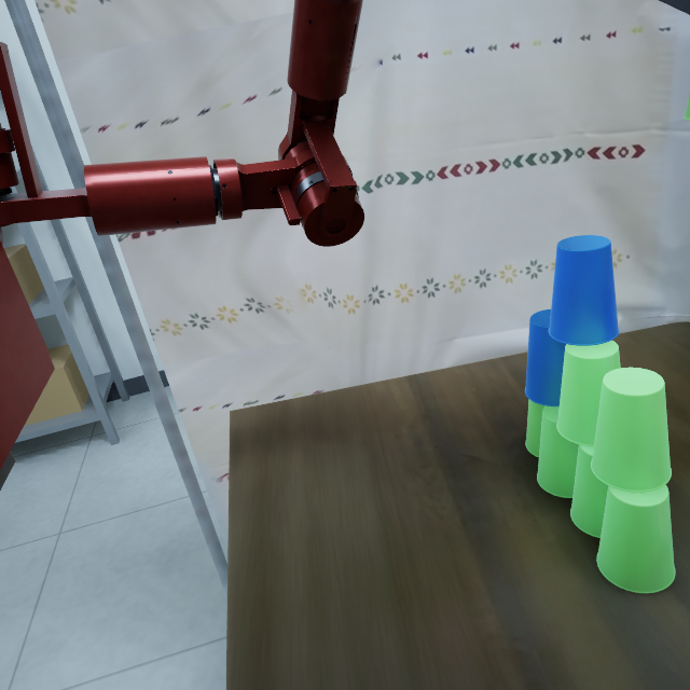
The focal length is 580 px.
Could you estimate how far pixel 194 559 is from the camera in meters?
1.657

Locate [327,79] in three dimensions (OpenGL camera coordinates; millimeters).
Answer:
(-16, 246, -541)

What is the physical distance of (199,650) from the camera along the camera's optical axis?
1379 mm

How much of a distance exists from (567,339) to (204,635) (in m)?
1.266

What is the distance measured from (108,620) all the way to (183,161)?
54.38 inches

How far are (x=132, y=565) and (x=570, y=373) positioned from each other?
5.084 ft

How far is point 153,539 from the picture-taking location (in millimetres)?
1763

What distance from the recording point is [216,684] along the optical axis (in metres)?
1.293

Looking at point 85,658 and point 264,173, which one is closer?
point 264,173

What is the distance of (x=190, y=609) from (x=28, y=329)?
135.7 cm

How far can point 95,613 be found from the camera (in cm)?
154.0

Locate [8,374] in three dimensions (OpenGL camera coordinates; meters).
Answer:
(-0.173, -0.015, -0.301)

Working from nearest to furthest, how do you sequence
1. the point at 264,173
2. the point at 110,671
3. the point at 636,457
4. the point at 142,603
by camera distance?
the point at 636,457 < the point at 264,173 < the point at 110,671 < the point at 142,603

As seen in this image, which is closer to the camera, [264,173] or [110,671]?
[264,173]

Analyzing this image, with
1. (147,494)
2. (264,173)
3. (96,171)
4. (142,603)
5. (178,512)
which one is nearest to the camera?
(96,171)

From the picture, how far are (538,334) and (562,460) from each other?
0.125m

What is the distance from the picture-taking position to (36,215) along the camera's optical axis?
52.4 centimetres

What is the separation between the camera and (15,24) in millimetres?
685

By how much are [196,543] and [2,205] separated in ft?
4.585

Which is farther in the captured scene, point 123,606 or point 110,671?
point 123,606

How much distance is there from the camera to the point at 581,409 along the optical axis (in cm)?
50.6

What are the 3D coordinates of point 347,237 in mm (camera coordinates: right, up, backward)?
(3, 110, -599)

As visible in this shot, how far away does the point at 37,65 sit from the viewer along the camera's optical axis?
703mm
